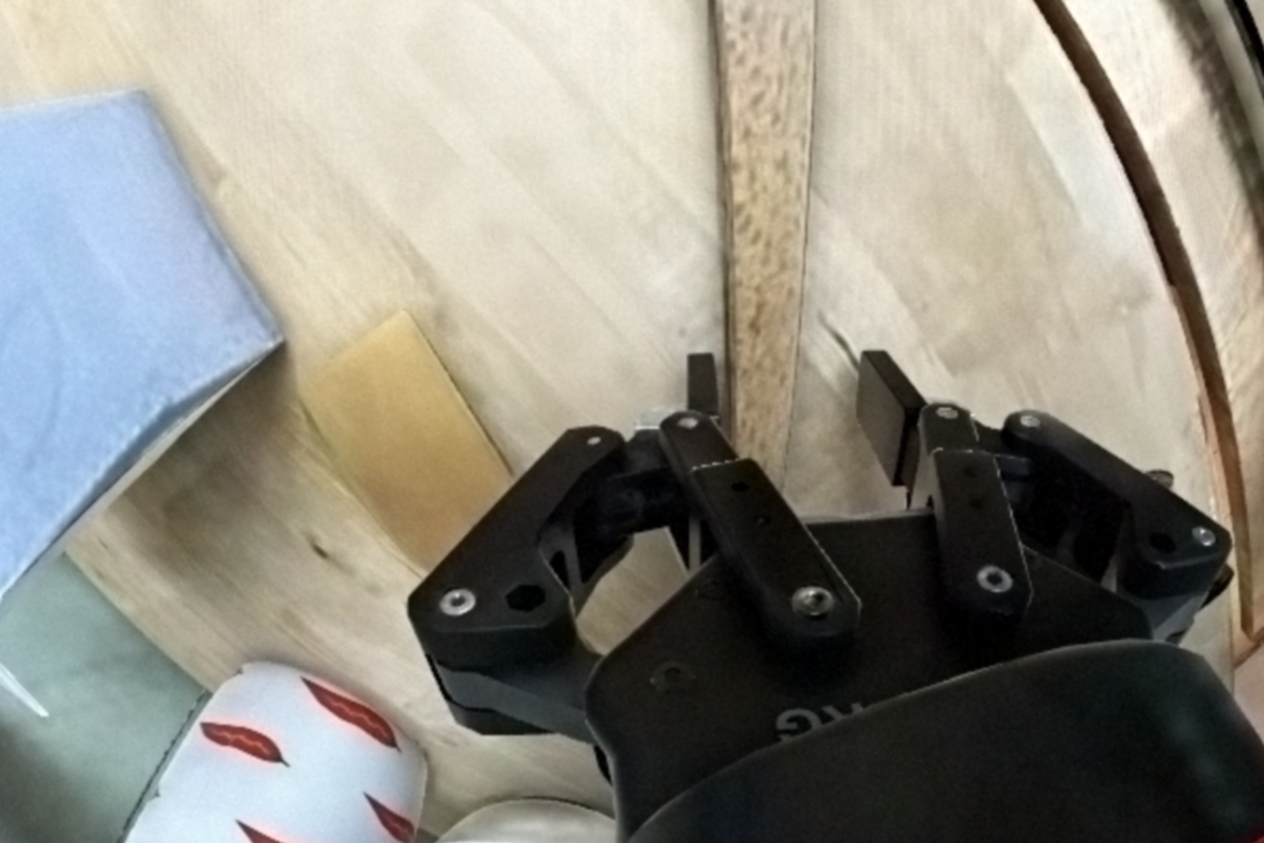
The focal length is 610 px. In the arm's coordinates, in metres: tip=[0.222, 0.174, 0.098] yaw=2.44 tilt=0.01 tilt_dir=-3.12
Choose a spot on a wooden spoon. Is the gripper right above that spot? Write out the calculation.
Wooden spoon: at (759, 134)
Going straight down, the gripper lands at: (783, 376)
Error right in the image ≈ -0.008 m
Error up in the image ≈ 0.068 m
Image right, in the arm's axes = (cos(yaw), sin(yaw)) = (cos(2.44), sin(2.44)) = (-0.764, 0.645)
Image up, in the arm's axes = (-sin(yaw), cos(yaw)) = (-0.645, -0.764)
Move = error right × image right + error up × image up = -0.008 × (-0.764, 0.645) + 0.068 × (-0.645, -0.764) = (-0.038, -0.057) m
Target = tip + move = (0.222, 0.174) + (-0.038, -0.057) = (0.184, 0.117) m
Distance to move = √((-0.038)² + (-0.057)²) = 0.069 m
Lined up (within 0.02 m)? 0.069 ≥ 0.02, so no
